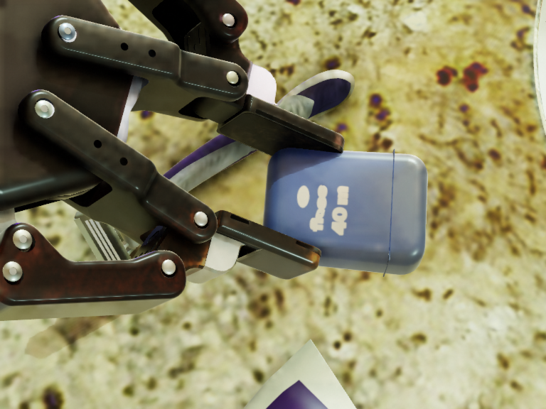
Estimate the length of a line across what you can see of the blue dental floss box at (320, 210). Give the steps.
Real size ≈ 5.2 cm
Edge pixels: (263, 208), (426, 214)
Size in pixels = √((426 - 263)² + (214 - 208)²) = 163 px
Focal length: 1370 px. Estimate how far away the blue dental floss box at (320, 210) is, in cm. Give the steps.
Depth = focal length · real size / size in pixels = 1370 · 5.2 / 163 = 43.7 cm
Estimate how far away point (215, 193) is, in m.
0.552
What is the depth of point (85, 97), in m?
0.401
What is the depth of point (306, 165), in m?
0.441
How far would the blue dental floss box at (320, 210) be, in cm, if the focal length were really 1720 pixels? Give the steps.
Depth = focal length · real size / size in pixels = 1720 · 5.2 / 163 = 54.9 cm
